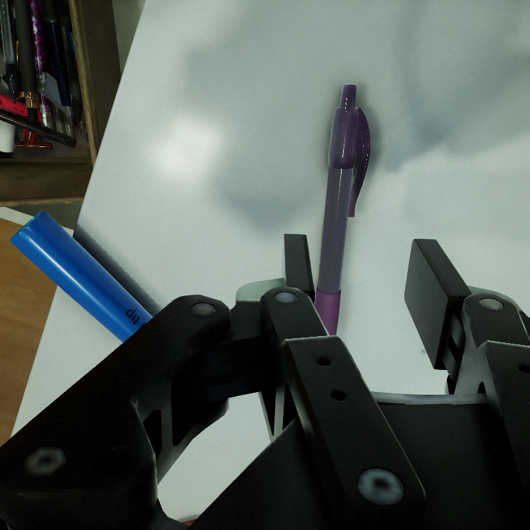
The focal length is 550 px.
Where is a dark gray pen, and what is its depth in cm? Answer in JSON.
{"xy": [32, 88], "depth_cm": 42.1}
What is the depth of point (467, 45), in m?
0.215
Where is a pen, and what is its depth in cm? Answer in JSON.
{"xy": [11, 40], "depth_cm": 41.1}
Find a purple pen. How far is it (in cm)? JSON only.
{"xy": [340, 206], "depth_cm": 23.0}
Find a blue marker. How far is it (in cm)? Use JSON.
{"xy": [78, 272], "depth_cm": 22.9}
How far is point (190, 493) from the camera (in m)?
0.312
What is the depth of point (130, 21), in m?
0.562
